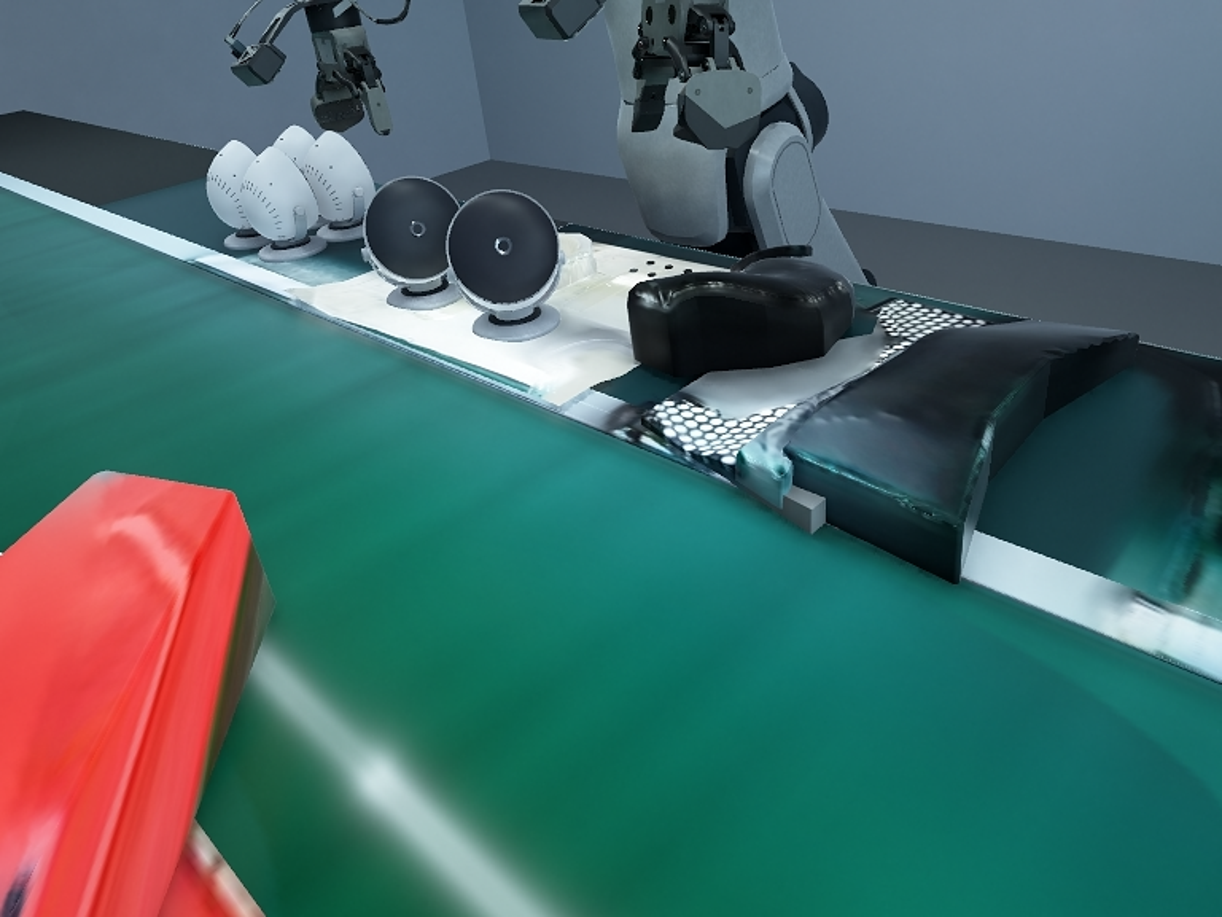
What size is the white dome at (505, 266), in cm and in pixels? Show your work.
Real size ≈ 15.2 cm
Edge pixels: (505, 189), (505, 342)
Apparent size = 342 − 189 = 153 px
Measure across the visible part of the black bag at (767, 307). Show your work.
Real size ≈ 21.8 cm
Edge pixels: (630, 335), (854, 290)
Apparent size = √((854 − 630)² + (335 − 290)²) = 228 px
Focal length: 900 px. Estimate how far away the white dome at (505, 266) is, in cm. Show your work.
Depth = focal length × real size / apparent size = 900 × 15.2 / 153 = 89.4 cm
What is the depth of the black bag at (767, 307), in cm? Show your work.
Depth = focal length × real size / apparent size = 900 × 21.8 / 228 = 86.1 cm
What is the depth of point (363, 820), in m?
0.453
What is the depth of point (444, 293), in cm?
106.1
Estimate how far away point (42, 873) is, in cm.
34.3
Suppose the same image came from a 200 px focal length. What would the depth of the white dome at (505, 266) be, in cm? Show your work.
Depth = focal length × real size / apparent size = 200 × 15.2 / 153 = 19.9 cm
